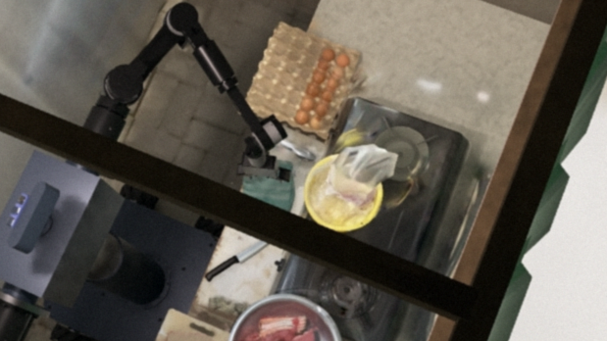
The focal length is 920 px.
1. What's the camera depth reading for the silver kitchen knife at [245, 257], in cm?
275 cm
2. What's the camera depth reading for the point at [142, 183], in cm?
117 cm
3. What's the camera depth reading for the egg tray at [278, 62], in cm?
289 cm
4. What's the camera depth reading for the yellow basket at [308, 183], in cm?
258 cm
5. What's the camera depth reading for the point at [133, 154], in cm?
118 cm
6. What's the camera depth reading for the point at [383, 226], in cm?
263 cm
